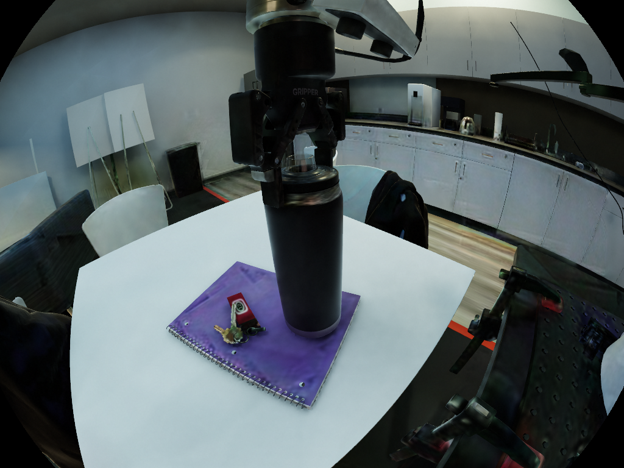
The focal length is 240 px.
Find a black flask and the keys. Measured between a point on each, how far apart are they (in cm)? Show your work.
Black flask: at (317, 266), depth ≈ 25.1 cm
Keys: at (229, 336), depth ≈ 31.3 cm
Gap in the image plane ≈ 17.0 cm
Depth gap = 31.3 − 25.1 = 6.2 cm
Straight-line distance = √(gap in the image plane² + depth gap²) = √(17.0² + 6.2²) = 18.1 cm
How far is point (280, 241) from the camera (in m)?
0.242
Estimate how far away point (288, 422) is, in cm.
21.9
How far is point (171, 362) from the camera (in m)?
0.283
